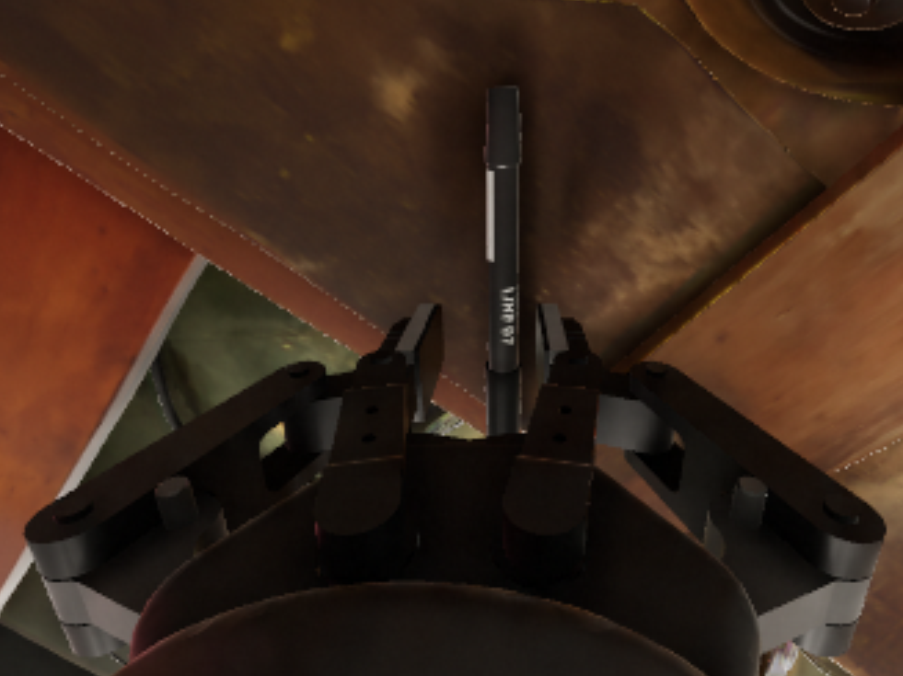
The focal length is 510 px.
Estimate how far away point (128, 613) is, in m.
0.07
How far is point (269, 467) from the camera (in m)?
0.12
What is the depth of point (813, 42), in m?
0.16
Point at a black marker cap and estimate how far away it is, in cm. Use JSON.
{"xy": [501, 387], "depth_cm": 18.1}
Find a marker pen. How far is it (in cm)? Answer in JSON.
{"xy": [506, 335], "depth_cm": 17.5}
